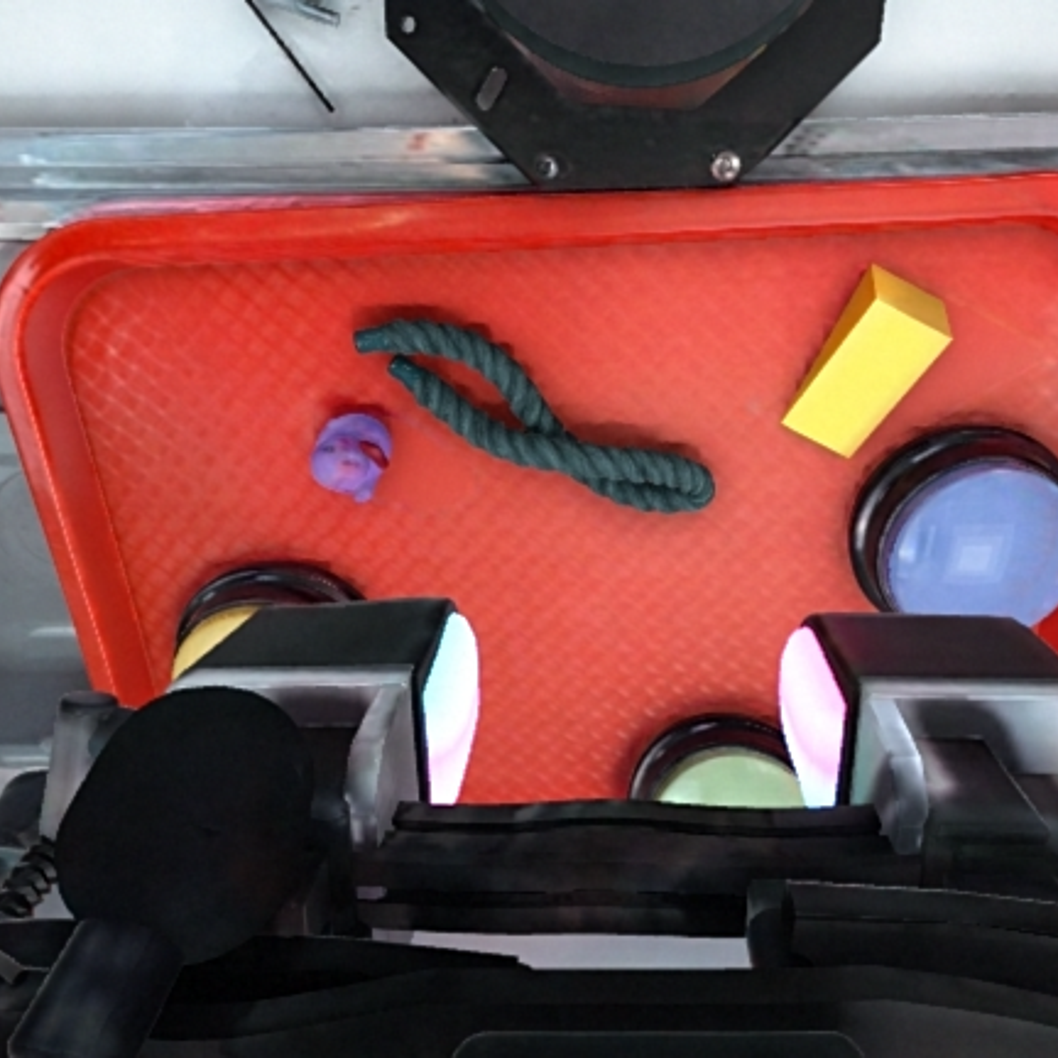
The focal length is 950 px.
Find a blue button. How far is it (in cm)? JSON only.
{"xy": [966, 513], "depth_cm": 33.5}
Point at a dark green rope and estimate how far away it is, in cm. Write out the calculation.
Location: (696, 491)
Opposite edges: (370, 328), (683, 511)
Apparent size = √((683 - 370)² + (511 - 328)²) = 363 px
Physical size ≈ 13.2 cm
Distance from the camera = focal length × physical size / apparent size = 950 × 13.2 / 363 = 34.5 cm
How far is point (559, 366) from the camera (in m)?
0.349
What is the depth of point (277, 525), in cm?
37.5
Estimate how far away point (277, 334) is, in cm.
34.4
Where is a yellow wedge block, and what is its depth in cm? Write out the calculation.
Location: (851, 361)
Opposite edges: (827, 447), (918, 289)
Apparent size = √((918 - 827)² + (447 - 289)²) = 182 px
Physical size ≈ 6.5 cm
Distance from the camera = focal length × physical size / apparent size = 950 × 6.5 / 182 = 33.9 cm
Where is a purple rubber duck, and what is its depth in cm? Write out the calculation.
Location: (358, 442)
Opposite edges: (335, 490), (369, 416)
Apparent size = √((369 - 335)² + (490 - 416)²) = 81 px
Physical size ≈ 3.1 cm
Distance from the camera = focal length × physical size / apparent size = 950 × 3.1 / 81 = 36.4 cm
